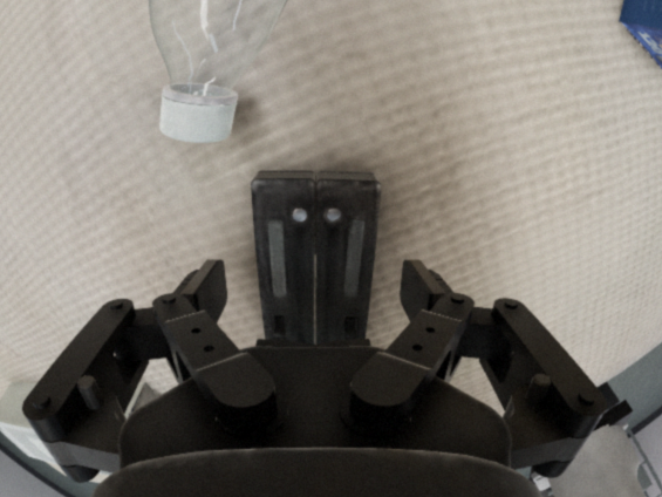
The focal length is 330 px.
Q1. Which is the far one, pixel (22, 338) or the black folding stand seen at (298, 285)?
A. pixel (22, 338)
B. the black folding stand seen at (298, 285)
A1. A. pixel (22, 338)

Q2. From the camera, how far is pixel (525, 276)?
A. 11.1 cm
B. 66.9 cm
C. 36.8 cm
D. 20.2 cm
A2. D. 20.2 cm

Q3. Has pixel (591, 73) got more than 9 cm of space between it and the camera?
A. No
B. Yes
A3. B. Yes

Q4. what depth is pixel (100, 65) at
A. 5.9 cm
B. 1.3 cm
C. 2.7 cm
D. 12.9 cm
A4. D. 12.9 cm

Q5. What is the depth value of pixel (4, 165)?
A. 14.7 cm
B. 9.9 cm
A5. A. 14.7 cm

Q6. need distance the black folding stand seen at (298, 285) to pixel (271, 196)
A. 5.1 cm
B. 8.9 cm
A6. A. 5.1 cm

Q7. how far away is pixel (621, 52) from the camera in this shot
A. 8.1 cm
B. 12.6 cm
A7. B. 12.6 cm

